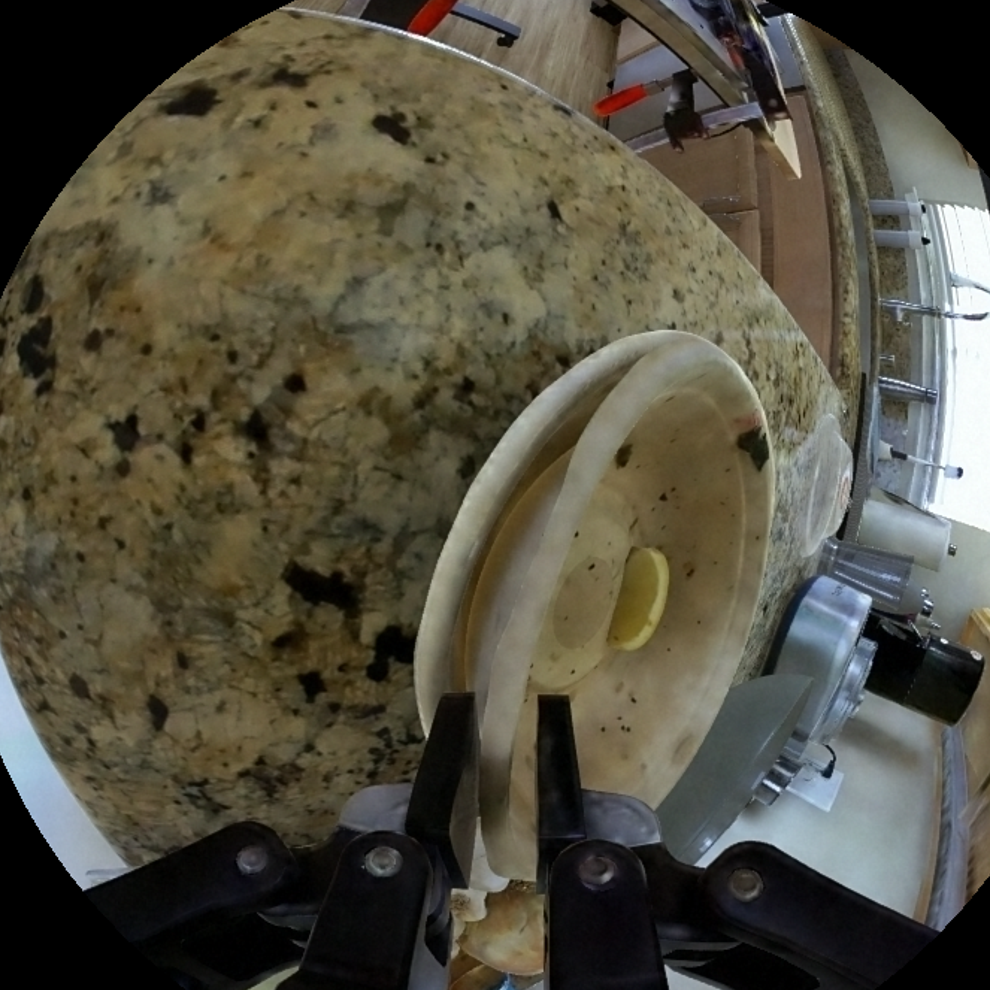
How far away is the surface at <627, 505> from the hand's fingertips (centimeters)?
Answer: 13.0 cm.
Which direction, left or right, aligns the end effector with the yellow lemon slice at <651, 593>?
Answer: Right.
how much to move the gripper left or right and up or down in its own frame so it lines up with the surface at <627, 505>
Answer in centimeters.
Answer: Right by 5.2 cm and up by 3.0 cm.
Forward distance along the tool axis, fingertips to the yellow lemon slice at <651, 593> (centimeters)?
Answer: 10.7 cm.
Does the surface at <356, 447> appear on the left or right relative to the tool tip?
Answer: Left.
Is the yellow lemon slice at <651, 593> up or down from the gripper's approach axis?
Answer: Down.
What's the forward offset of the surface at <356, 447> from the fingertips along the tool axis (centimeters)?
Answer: 5.4 cm.
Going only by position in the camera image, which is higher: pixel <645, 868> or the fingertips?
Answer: The fingertips.
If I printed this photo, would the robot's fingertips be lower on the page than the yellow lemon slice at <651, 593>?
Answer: Yes.
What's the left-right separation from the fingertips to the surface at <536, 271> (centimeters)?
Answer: Right by 0.8 cm.
